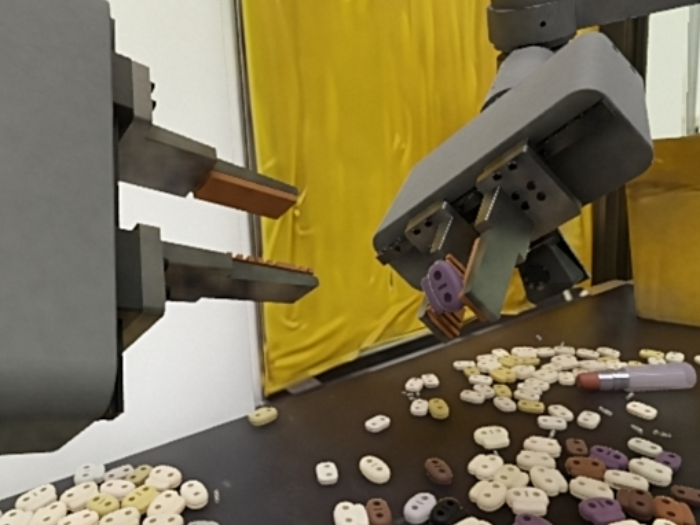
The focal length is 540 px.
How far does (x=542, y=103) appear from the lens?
0.773ft

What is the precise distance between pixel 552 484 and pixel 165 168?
0.818 ft

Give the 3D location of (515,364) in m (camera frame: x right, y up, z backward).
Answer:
(0.132, -0.080, -0.444)

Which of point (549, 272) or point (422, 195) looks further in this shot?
point (422, 195)

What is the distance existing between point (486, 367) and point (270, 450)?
0.19m

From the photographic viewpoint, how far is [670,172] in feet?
1.67

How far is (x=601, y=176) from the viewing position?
0.767 ft

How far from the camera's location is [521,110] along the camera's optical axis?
9.96 inches

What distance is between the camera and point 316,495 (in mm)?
295

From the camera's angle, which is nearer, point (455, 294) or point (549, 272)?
point (455, 294)

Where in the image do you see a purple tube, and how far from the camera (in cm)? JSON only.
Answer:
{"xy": [612, 380], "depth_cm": 39.9}

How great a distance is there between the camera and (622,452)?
0.33 metres

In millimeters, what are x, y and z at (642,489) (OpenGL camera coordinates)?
(147, -113, -285)

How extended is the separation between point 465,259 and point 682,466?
0.19 m

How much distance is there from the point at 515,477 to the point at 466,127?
0.20m

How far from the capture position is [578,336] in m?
0.51

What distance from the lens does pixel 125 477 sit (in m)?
0.31
